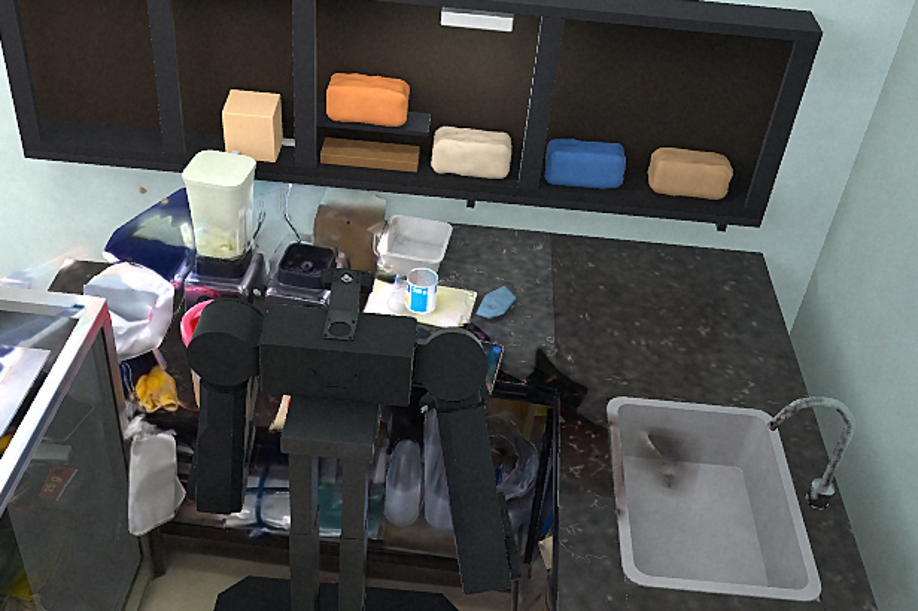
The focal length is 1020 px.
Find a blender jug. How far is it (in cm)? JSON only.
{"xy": [231, 237], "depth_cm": 242.8}
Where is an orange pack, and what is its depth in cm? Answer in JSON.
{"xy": [379, 96], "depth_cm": 238.6}
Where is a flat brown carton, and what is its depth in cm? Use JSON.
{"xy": [377, 157], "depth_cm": 250.1}
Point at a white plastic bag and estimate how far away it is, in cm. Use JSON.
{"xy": [154, 462], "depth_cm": 246.8}
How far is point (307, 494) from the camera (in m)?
1.810
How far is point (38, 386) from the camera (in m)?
2.248
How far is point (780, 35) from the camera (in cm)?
221.7
